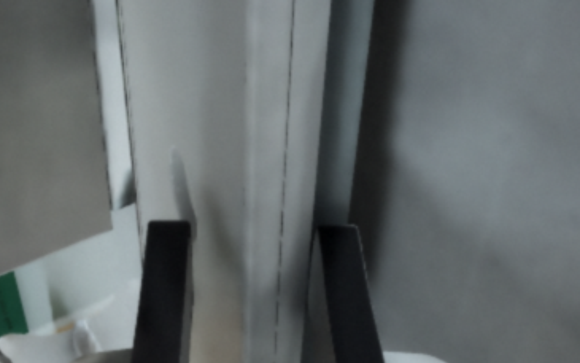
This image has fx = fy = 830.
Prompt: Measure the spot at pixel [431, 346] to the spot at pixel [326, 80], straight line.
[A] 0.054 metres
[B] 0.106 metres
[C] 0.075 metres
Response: [C]

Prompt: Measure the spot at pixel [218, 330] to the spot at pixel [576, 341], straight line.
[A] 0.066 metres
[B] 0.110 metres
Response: [A]

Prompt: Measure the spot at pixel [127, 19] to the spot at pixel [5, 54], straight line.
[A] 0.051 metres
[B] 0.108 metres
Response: [A]

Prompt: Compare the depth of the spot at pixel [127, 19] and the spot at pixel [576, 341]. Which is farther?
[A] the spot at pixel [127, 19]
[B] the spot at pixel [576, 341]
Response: [A]

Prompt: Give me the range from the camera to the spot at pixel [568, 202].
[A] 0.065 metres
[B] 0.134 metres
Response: [B]

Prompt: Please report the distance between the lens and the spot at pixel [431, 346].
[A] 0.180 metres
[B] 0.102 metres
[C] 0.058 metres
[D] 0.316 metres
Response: [A]

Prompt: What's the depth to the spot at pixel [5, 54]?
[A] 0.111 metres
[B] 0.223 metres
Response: [B]

